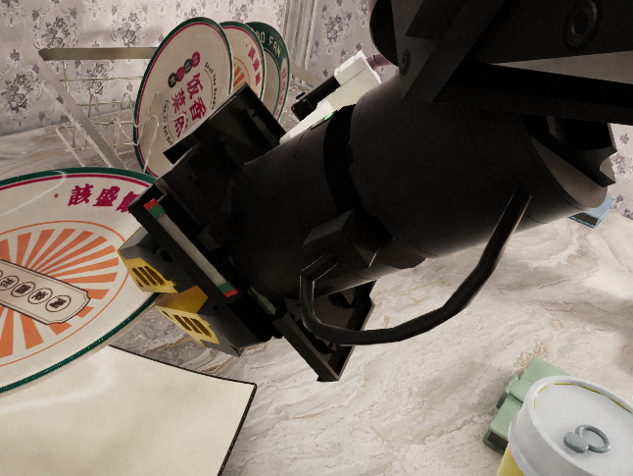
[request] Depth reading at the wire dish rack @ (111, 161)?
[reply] approximately 478 mm
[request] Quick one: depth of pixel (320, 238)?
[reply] approximately 172 mm
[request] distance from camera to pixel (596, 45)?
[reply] approximately 80 mm
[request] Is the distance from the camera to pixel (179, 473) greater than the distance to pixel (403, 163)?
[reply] yes
